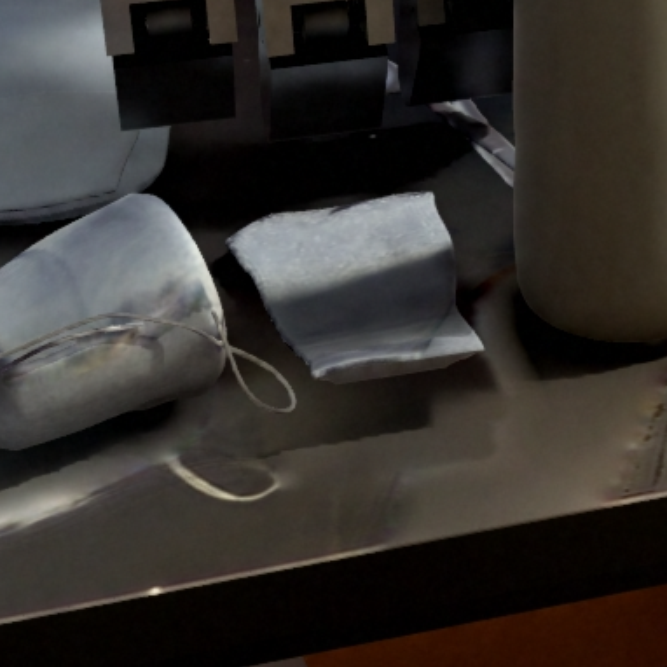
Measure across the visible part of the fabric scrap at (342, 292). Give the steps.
Actual size ≈ 4.5 cm
Opposite edges: (265, 306), (455, 274)
Size in pixels = √((455 − 265)² + (306 − 274)²) = 193 px
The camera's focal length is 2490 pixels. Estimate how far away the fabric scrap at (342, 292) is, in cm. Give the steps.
Distance = focal length × actual size / size in pixels = 2490 × 4.5 / 193 = 58.1 cm
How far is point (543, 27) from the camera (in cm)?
53.3
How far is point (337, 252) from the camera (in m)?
0.600
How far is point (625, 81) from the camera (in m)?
0.531
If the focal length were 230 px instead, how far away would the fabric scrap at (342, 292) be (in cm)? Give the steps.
Distance = focal length × actual size / size in pixels = 230 × 4.5 / 193 = 5.4 cm
